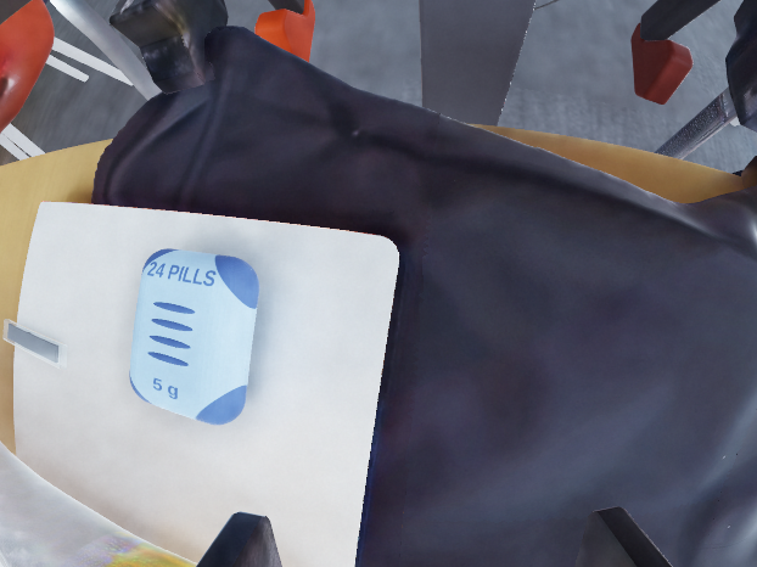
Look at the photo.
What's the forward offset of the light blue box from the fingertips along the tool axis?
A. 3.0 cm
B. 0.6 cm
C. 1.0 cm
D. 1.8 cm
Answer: A
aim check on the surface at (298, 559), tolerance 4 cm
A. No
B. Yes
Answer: A
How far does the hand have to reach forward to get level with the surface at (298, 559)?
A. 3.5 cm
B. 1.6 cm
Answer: A
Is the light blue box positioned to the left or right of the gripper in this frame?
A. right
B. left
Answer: B
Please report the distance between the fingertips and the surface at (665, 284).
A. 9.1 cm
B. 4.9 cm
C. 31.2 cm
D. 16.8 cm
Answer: A
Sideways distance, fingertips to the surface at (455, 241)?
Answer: right by 0.9 cm
